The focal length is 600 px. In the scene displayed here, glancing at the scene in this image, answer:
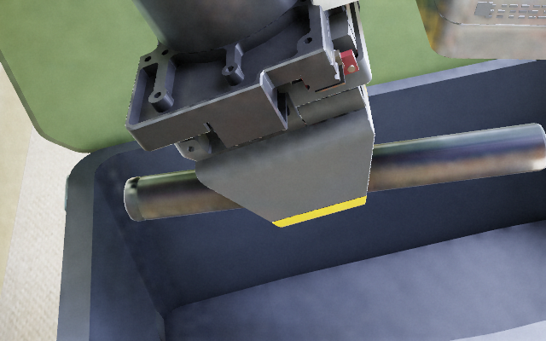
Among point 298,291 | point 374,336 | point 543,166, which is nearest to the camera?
point 543,166

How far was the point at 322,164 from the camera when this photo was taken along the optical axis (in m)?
0.194

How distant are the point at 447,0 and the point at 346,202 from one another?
0.077m

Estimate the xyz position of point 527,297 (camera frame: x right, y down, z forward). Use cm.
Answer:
(18.0, 8.9, 42.4)

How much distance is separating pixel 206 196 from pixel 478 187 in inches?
9.85

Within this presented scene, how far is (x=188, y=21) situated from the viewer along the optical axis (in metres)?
0.166

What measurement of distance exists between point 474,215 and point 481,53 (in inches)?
11.86

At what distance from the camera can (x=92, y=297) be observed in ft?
0.904

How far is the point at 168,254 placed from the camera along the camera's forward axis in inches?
16.09

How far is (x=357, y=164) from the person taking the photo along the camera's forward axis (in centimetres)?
19.5

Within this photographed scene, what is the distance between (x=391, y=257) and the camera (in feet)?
1.514

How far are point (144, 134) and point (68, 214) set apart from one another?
16.5 centimetres

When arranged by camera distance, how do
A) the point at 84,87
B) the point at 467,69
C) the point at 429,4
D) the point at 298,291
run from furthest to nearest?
the point at 298,291 → the point at 467,69 → the point at 84,87 → the point at 429,4

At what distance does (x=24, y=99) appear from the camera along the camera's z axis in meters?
0.318

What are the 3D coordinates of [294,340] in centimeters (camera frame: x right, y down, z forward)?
(1.5, 11.9, 41.9)

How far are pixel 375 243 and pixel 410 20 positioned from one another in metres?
0.182

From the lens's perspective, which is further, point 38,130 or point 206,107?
point 38,130

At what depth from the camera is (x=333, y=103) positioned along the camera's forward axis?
181 millimetres

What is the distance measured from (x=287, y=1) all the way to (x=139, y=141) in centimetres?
5.7

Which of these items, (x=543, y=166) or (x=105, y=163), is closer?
(x=543, y=166)

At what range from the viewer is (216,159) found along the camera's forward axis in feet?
0.653

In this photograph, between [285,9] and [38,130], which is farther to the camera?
[38,130]

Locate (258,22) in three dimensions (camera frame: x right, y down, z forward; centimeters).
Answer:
(-0.4, -4.1, 16.8)
